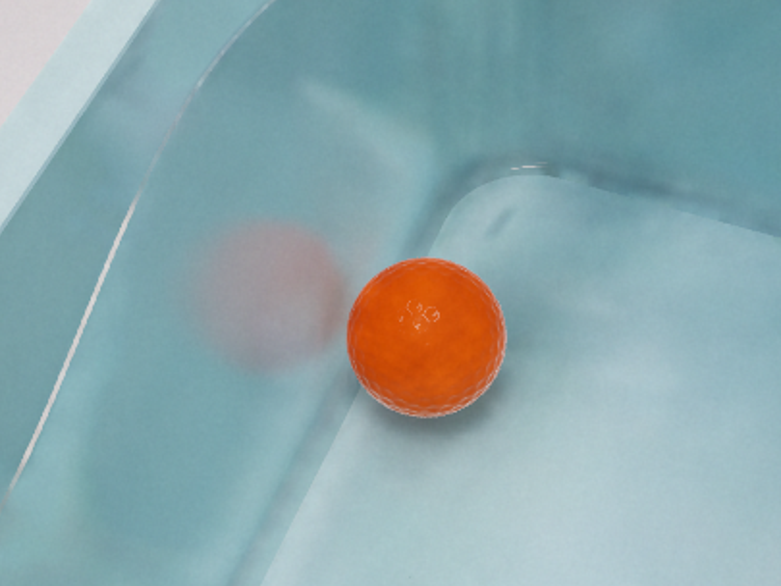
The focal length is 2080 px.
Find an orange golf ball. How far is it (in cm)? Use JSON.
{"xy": [448, 332], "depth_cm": 54.3}
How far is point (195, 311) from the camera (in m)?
0.47
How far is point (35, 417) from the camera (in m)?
0.41
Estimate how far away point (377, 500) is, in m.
0.56
